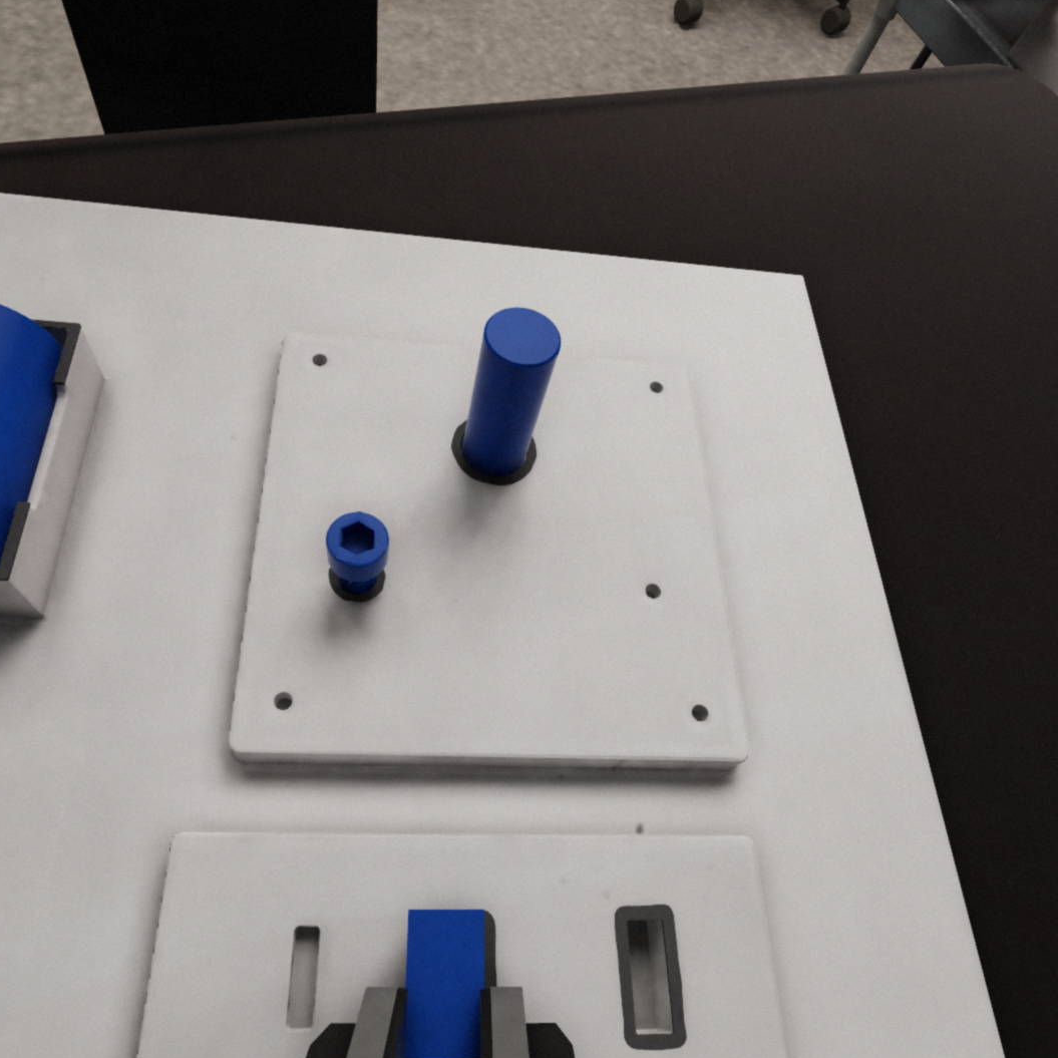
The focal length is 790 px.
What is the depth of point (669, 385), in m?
0.21
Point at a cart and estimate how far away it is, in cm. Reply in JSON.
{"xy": [997, 7], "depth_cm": 114.2}
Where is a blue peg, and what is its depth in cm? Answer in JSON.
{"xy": [517, 394], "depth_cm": 16.6}
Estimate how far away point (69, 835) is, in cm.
15.4
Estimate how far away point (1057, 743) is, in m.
0.20
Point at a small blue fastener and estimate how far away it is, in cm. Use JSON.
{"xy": [363, 559], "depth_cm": 15.9}
